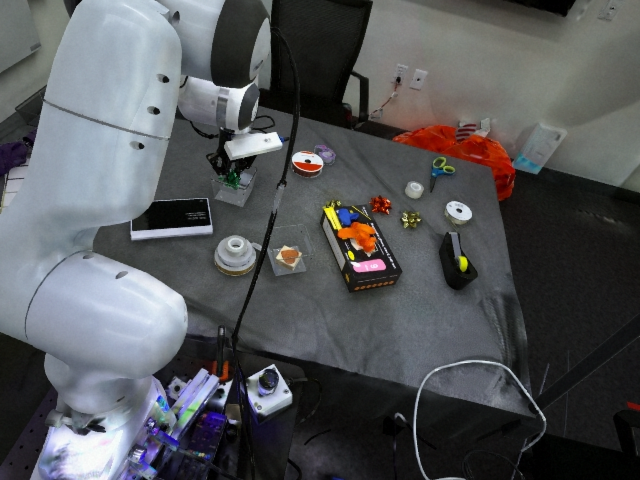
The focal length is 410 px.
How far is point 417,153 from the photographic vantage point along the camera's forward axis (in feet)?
4.839

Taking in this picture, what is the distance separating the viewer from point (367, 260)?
1013mm

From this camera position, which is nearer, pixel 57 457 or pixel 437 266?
pixel 57 457

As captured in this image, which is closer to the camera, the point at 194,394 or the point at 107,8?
the point at 107,8

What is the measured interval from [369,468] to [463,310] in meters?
0.751

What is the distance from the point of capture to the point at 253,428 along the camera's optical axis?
763 millimetres

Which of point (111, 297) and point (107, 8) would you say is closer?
point (107, 8)

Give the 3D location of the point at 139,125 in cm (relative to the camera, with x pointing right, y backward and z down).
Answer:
(-16.1, -36.5, -10.2)

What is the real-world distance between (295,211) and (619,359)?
180.0 cm

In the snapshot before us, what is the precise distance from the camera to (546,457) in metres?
1.106

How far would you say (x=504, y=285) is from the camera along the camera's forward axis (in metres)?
1.121

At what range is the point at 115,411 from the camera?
0.554 m

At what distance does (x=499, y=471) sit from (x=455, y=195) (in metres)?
1.027

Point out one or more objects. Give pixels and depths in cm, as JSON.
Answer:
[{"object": "emergency stop box", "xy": [261, 388], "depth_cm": 72.6}, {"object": "black glove box", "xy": [360, 257], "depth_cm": 101.4}]

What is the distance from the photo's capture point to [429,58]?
2412 mm

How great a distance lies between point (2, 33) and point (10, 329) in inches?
42.70

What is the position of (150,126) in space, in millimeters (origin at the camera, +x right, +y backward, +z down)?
(-155, -373, -104)

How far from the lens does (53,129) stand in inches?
13.77
